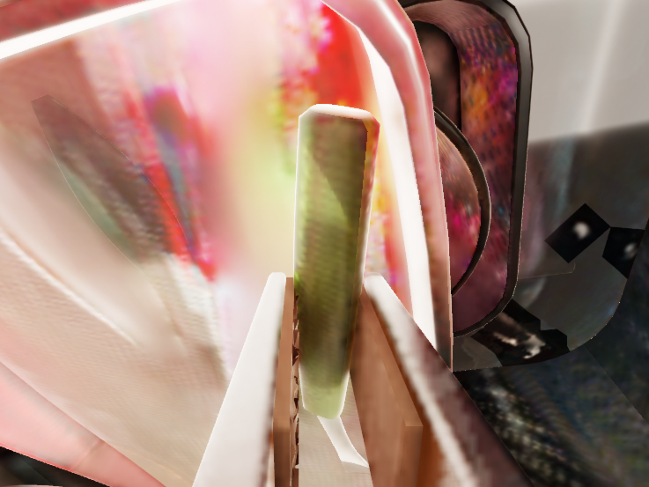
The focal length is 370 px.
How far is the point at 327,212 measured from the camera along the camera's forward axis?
0.218 ft

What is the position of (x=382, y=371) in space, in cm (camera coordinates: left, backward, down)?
(-0.8, -5.5, 2.0)

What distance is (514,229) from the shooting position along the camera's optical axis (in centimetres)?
15.1

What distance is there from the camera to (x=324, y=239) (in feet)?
0.228

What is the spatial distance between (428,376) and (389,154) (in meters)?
0.041

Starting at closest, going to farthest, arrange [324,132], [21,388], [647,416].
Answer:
[324,132] → [21,388] → [647,416]

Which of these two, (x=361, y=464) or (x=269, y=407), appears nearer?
(x=269, y=407)

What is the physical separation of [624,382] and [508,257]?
0.125 m

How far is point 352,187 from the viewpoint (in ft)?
0.205

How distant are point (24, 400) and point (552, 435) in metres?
0.257

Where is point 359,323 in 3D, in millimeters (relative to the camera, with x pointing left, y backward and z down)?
(-7, -77, 17)

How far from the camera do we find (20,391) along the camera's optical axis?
120mm

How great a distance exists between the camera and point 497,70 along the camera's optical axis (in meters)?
0.133

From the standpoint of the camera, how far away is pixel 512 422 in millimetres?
217

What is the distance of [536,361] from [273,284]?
0.231 meters

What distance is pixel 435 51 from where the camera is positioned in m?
0.152

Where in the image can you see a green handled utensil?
(321, 196)
